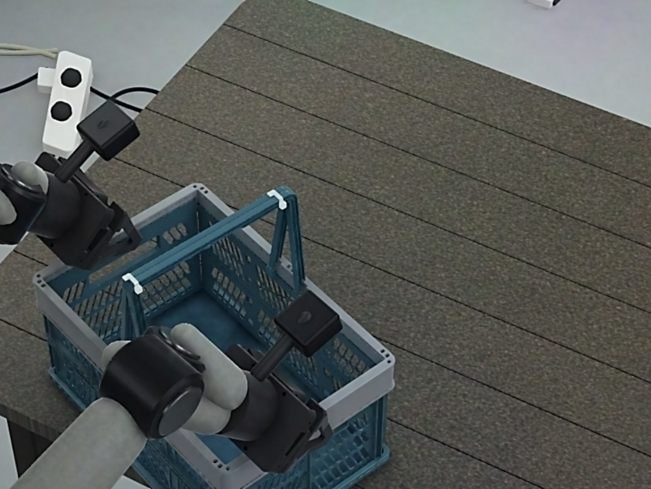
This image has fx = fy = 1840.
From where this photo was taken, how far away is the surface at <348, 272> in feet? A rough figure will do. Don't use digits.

Six feet

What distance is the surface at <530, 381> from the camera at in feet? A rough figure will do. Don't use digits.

Six feet

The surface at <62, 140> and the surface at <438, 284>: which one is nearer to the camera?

The surface at <438, 284>

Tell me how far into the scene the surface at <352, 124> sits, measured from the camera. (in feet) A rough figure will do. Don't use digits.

Seven feet

